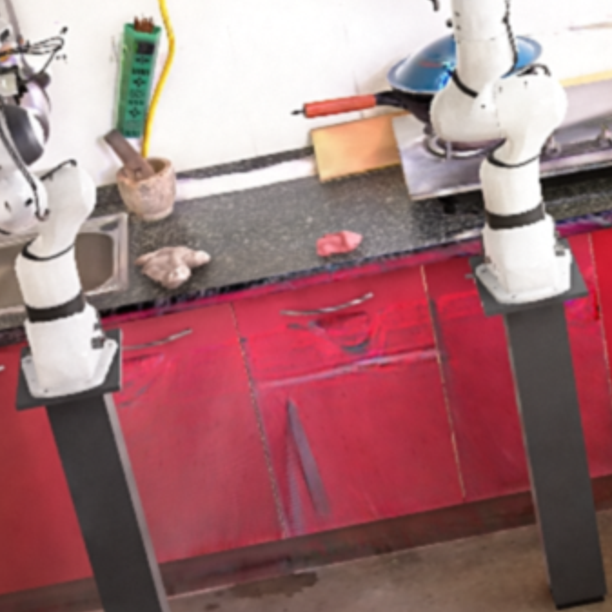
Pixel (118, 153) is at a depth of 470 centimetres.
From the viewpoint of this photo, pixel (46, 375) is 407 centimetres away.
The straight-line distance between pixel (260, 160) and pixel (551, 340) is 96 centimetres.
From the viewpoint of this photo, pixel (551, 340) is 415 centimetres away.
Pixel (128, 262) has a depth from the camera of 456 centimetres.
